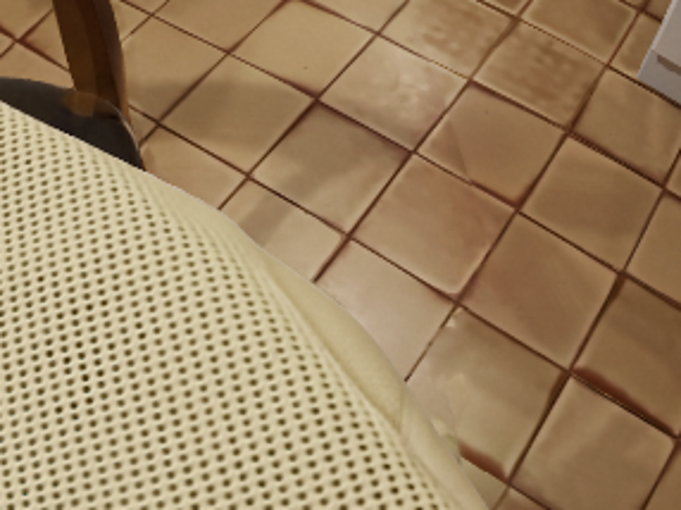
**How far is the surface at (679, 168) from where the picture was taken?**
Its depth is about 1.26 meters.

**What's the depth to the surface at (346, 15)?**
About 1.41 meters.

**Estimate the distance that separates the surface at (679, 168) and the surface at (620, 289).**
I'd say 0.29 meters.

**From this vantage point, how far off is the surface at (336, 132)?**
1.28 meters from the camera.

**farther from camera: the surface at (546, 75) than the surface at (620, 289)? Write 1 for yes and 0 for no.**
1

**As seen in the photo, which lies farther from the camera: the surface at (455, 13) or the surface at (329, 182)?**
The surface at (455, 13) is more distant.

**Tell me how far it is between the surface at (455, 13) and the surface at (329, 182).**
Somewhere around 0.47 meters.

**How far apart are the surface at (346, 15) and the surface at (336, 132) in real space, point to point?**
~0.28 meters

